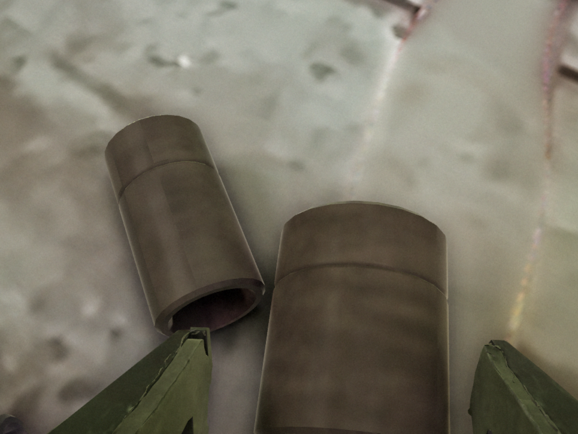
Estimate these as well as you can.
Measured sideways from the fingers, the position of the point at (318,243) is 0.4 cm to the left.
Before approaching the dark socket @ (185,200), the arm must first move 3.1 cm to the left and 1.6 cm up.
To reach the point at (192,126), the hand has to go left.
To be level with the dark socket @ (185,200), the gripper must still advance 2.5 cm.
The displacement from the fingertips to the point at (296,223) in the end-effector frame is 0.8 cm to the left, 1.7 cm up and 1.7 cm forward.
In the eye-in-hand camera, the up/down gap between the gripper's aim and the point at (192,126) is 2.3 cm up.
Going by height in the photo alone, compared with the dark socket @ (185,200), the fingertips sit lower.
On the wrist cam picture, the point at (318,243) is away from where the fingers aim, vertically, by 1.7 cm up.
